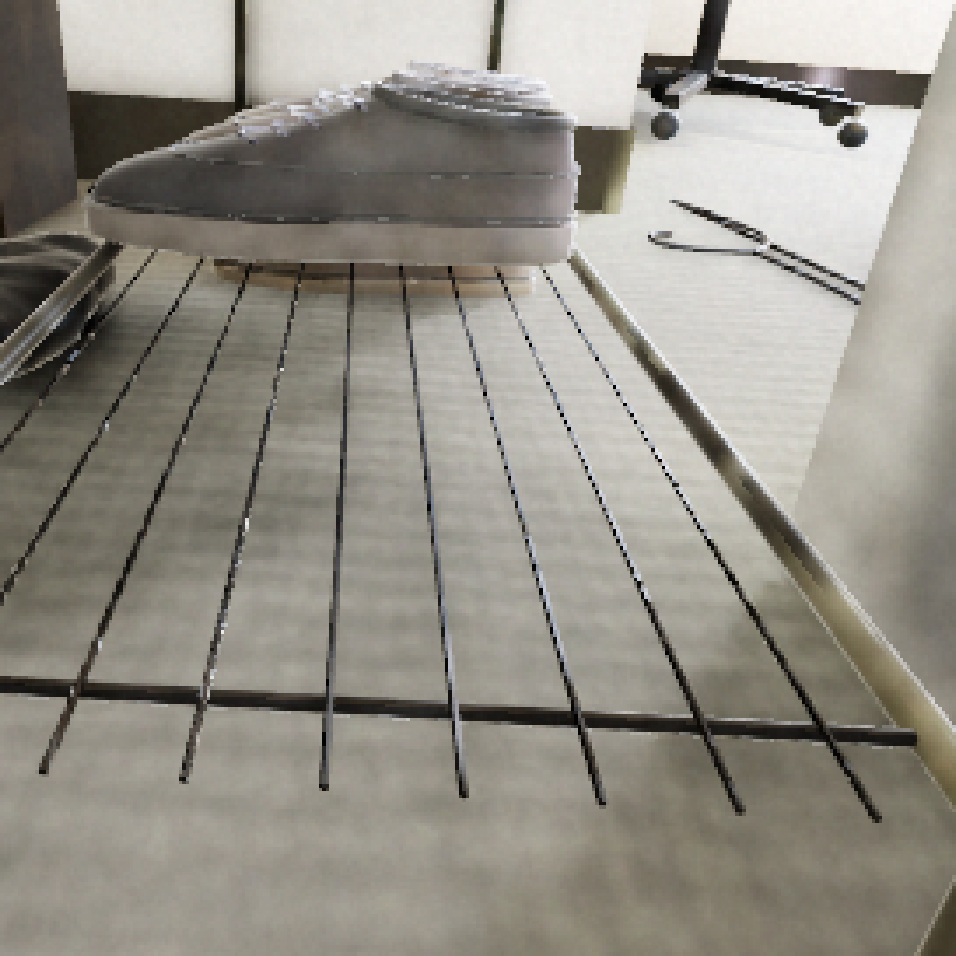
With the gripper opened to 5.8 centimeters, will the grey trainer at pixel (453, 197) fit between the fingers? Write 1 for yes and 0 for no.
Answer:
0
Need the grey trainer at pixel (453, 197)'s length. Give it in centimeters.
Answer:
It's about 25.4 centimeters long.
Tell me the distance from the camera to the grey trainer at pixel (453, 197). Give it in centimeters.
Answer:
Depth: 46.1 centimeters.
